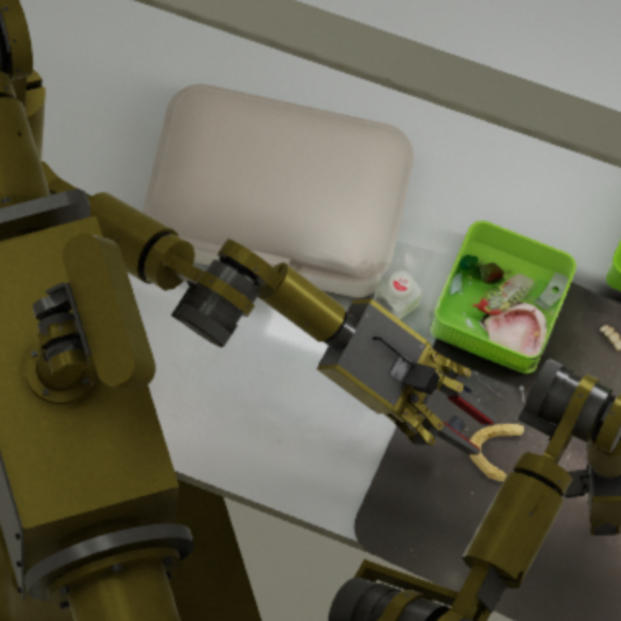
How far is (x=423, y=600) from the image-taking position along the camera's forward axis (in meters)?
4.13

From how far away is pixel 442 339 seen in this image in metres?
4.58

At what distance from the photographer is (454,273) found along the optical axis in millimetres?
4586

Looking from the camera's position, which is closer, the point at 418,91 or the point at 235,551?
the point at 418,91

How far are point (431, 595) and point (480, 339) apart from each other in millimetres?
460

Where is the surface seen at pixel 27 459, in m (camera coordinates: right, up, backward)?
(-0.281, -0.147, -3.929)

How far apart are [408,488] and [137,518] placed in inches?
24.14

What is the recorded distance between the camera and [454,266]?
4.55 meters

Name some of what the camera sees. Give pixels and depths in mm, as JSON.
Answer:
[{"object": "green plastic basket", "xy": [518, 248], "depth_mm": 4602}]

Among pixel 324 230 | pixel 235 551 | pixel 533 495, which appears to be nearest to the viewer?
pixel 533 495

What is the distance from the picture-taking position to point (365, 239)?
14.769 feet

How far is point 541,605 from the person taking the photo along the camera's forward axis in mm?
4504

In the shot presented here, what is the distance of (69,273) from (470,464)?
86.0 centimetres

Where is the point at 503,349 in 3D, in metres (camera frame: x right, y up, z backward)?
(0.219, -0.044, -4.523)

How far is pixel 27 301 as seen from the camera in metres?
3.98

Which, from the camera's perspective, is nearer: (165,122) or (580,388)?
(580,388)

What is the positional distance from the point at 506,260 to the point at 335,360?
35.4 cm

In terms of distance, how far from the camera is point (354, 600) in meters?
4.14
